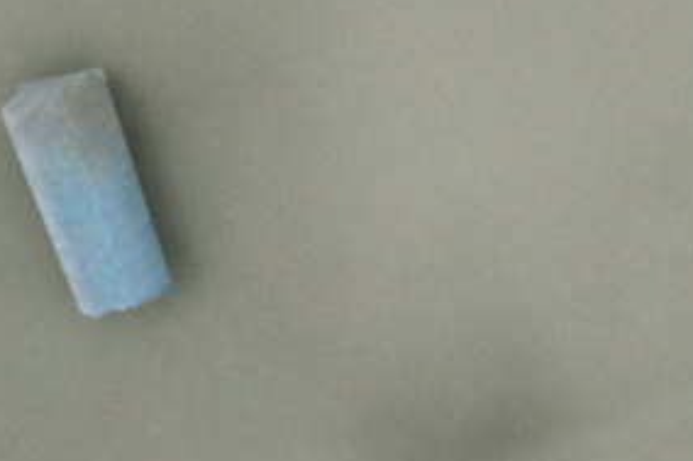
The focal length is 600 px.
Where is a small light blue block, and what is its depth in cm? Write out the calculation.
Pixel: (118, 225)
Opposite edges: (47, 78), (124, 309)
Size in pixels = √((124 - 47)² + (309 - 78)²) = 243 px
Real size ≈ 4.6 cm
Distance = focal length × real size / size in pixels = 600 × 4.6 / 243 = 11.4 cm
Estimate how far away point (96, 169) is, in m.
0.110
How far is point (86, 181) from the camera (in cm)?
10.9
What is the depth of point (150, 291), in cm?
12.3
